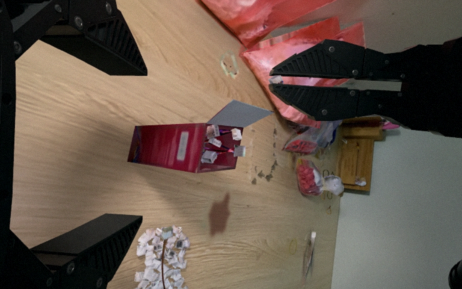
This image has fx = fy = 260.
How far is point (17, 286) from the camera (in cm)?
9.9
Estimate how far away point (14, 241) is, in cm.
8.6
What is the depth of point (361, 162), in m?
0.75
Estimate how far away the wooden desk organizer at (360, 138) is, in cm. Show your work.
Actual size ≈ 9.9 cm
Opposite edges: (337, 149), (373, 153)
Apparent size = √((373 − 337)² + (153 − 149)²) = 36 px
Distance = focal length × actual size / apparent size = 260 × 9.9 / 36 = 71.5 cm
